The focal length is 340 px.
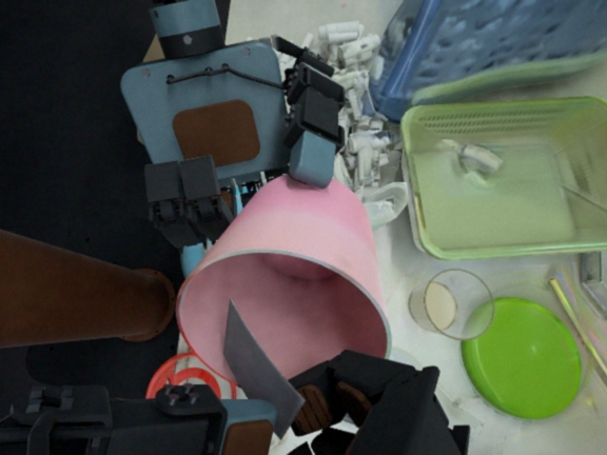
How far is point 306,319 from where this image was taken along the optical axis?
219 mm

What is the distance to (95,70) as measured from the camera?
1.42 metres

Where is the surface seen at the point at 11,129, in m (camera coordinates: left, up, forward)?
(1.191, 0.400, 1.331)

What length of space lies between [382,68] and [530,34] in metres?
0.21

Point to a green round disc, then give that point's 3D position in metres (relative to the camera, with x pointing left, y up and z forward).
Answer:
[512,369], at (-0.266, -0.181, 0.438)

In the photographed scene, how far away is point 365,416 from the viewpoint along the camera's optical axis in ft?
0.36

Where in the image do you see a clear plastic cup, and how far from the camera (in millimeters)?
[473, 305], 434 millimeters

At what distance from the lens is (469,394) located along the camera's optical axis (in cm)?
44.5

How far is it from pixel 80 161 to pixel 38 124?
258mm

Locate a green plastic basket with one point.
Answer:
(582, 157)

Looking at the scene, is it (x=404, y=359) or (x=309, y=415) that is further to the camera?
(x=404, y=359)

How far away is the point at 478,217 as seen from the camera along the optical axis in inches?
19.97

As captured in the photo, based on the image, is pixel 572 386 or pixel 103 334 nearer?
pixel 572 386

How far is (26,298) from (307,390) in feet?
1.46

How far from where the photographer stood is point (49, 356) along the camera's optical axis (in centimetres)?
85.4

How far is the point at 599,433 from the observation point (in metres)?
0.44

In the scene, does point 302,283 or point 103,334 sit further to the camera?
point 103,334

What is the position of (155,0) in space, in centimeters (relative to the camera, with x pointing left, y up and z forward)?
(9.0, 13.8, 20.2)

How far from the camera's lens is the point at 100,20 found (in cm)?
148.5

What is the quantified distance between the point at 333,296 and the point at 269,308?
0.144 ft
